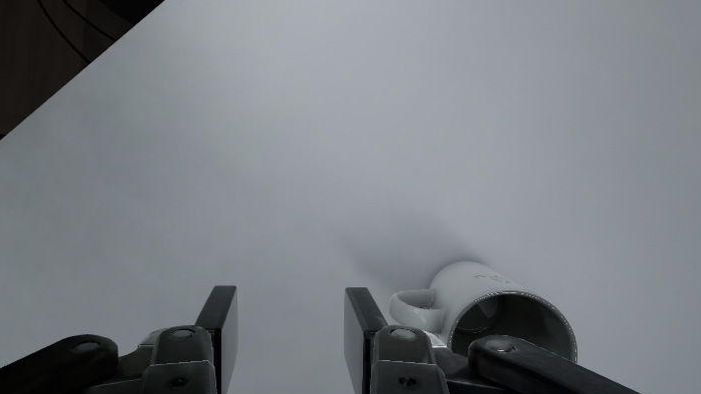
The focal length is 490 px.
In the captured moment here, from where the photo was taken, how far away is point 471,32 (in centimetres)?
46.2

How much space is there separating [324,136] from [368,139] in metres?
0.04

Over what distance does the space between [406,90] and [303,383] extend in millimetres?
299

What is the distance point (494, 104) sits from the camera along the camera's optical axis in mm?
468

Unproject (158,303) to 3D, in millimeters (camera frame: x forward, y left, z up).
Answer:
(482, 194, -107)

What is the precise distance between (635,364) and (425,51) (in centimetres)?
34.2

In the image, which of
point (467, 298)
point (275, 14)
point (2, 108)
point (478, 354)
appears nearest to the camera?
point (478, 354)

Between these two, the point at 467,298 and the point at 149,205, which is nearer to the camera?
the point at 467,298

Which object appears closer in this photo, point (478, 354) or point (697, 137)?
point (478, 354)

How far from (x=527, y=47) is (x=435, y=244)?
7.83 inches

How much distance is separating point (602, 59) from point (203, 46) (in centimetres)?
36.7

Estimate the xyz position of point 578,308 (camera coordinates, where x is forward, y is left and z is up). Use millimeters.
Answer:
(486, -205, -100)

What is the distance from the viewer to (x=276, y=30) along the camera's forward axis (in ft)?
1.51

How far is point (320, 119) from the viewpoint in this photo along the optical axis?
1.534 ft

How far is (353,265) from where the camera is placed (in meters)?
0.48

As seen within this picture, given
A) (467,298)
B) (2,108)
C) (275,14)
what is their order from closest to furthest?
(467,298)
(275,14)
(2,108)

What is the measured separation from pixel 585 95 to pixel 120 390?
471 millimetres

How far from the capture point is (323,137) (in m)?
0.47

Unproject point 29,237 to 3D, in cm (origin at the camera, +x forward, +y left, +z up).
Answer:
(47.4, 33.1, -4.3)

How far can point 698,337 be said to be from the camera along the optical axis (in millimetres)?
490

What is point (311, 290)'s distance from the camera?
482mm

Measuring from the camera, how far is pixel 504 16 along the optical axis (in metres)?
0.46
